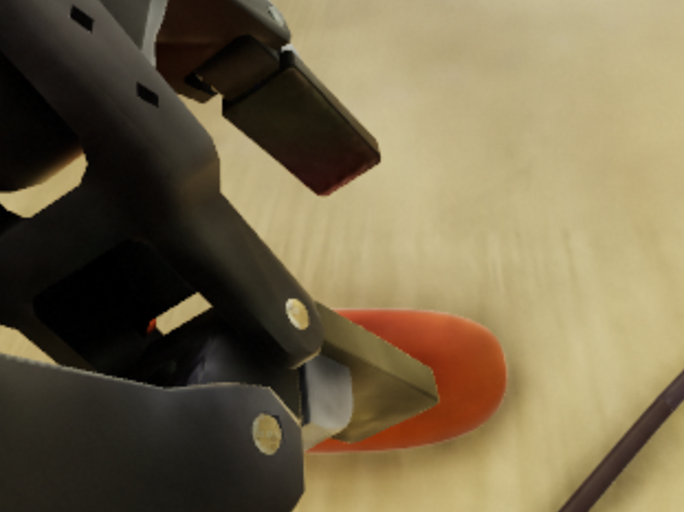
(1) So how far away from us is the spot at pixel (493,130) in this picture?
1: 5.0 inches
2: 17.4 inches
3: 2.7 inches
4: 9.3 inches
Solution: 4: 9.3 inches
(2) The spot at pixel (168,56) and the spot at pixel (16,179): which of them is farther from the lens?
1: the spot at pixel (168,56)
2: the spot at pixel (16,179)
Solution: 1: the spot at pixel (168,56)
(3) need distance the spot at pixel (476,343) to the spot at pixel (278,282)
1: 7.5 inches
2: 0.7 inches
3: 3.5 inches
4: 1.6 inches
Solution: 3: 3.5 inches
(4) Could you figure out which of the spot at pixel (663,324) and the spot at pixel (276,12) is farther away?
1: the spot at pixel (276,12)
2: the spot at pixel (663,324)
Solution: 2: the spot at pixel (663,324)
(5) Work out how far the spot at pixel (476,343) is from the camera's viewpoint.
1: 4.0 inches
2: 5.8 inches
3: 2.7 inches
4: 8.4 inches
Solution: 2: 5.8 inches
